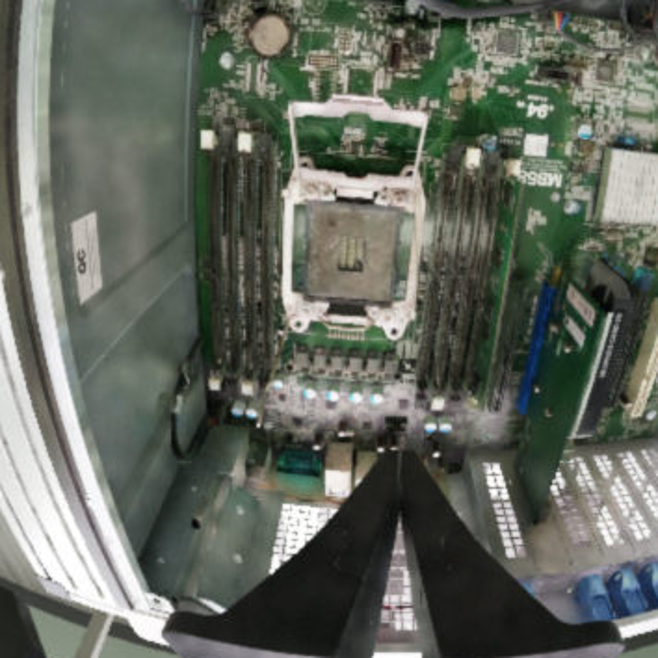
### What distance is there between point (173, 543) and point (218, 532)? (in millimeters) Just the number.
33

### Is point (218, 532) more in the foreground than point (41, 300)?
No

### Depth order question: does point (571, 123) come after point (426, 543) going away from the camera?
Yes

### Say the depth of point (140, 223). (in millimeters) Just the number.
217

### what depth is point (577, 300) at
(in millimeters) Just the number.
235

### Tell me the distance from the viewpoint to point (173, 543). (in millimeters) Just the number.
255

